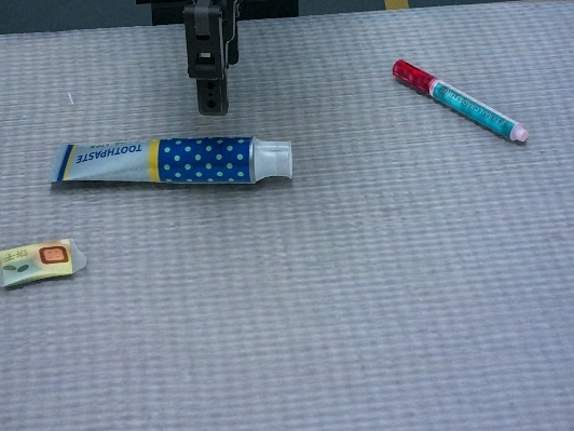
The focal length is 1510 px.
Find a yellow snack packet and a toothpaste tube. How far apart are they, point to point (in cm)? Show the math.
Yellow snack packet: pixel (15, 270), depth ~ 110.5 cm
Toothpaste tube: pixel (247, 165), depth ~ 117.5 cm
Difference across the image ~ 18.5 cm
Depth difference = 117.5 - 110.5 = 7.0 cm
Total distance = sqrt(difference across the image**2 + depth difference**2) = sqrt(18.5**2 + 7.0**2) = 19.8 cm
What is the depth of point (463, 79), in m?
1.33
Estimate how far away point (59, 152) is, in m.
1.22
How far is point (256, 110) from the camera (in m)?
1.29
